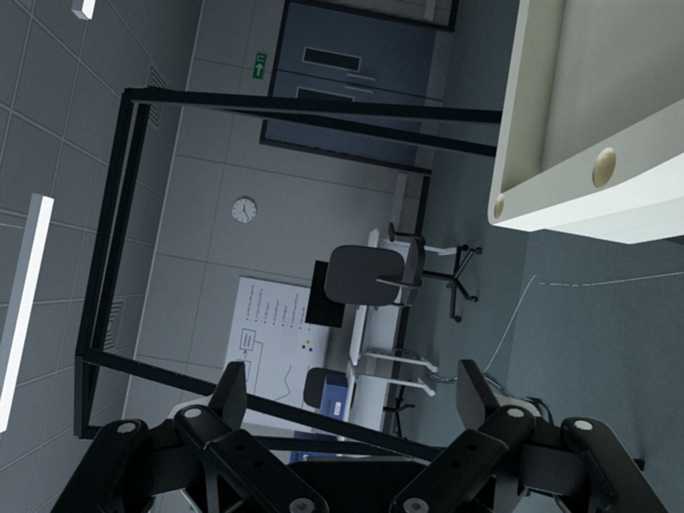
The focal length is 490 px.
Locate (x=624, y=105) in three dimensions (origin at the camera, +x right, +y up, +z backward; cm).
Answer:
(16.0, 8.6, -27.8)

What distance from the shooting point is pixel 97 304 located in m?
1.299

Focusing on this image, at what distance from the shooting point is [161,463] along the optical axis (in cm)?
14.6

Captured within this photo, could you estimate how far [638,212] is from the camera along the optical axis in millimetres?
281

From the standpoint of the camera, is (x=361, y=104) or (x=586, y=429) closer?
(x=586, y=429)

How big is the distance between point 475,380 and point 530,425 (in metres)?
0.032

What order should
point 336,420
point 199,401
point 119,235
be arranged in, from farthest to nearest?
1. point 119,235
2. point 336,420
3. point 199,401

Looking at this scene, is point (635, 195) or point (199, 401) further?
point (635, 195)

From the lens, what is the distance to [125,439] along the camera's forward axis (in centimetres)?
14.0

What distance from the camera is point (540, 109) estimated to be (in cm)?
37.8

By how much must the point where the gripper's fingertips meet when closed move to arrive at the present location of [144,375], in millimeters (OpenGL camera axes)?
(-514, -259, -1056)

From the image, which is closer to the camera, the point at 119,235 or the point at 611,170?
the point at 611,170

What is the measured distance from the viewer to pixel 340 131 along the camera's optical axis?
145.2 centimetres

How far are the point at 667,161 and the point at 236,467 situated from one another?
0.189m

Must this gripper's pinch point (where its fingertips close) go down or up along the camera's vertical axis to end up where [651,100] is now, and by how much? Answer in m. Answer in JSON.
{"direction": "up", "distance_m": 0.128}

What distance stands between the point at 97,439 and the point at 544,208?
0.256m

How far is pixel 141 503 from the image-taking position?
147 mm

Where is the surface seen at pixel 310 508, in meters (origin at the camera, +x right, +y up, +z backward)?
(-0.007, -0.056, -0.108)

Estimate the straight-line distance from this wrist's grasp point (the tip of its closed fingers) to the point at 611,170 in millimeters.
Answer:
162

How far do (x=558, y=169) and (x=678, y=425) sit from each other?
1.637 metres

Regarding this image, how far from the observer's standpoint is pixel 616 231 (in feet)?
1.097

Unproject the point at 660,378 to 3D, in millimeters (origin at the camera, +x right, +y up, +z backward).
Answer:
(1055, -403, -1620)

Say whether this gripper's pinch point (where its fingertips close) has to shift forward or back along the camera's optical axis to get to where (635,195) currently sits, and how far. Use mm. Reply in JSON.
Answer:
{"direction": "forward", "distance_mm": 20}

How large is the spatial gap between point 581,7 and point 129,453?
1.298 ft

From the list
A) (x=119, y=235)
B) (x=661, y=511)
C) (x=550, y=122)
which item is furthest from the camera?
(x=119, y=235)

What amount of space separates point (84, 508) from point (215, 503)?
0.033m

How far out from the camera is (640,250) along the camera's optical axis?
1835 millimetres
